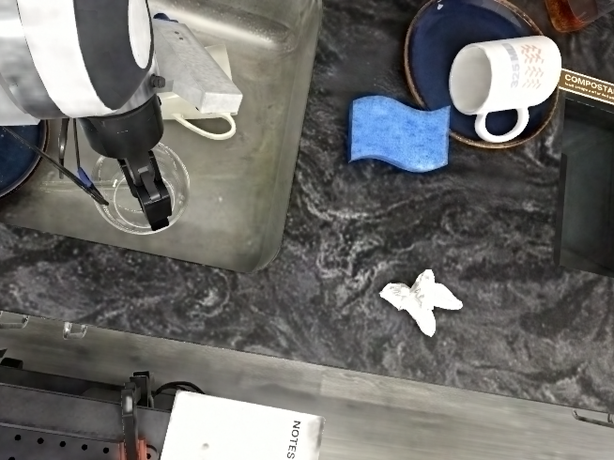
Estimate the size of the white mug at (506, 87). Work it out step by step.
Actual span ~ 11.7 cm
Opposite edges: (501, 39), (512, 137)
Apparent span = sqrt((512 - 501)**2 + (137 - 39)**2) = 99 px
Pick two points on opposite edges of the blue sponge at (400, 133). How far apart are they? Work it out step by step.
Actual span ~ 11.8 cm
Opposite edges: (349, 127), (448, 140)
Apparent span = sqrt((448 - 349)**2 + (140 - 127)**2) = 100 px
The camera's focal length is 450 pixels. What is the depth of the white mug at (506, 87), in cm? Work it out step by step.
Depth = focal length * actual span / apparent span = 450 * 11.7 / 99 = 53.2 cm
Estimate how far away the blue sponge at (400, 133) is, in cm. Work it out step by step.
Depth = focal length * actual span / apparent span = 450 * 11.8 / 100 = 53.1 cm
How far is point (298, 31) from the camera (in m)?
0.648
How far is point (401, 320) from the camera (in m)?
0.537
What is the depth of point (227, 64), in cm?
58.2
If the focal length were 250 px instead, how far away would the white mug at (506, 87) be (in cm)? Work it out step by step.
Depth = focal length * actual span / apparent span = 250 * 11.7 / 99 = 29.5 cm
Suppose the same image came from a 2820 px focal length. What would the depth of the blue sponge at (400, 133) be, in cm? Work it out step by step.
Depth = focal length * actual span / apparent span = 2820 * 11.8 / 100 = 332.8 cm
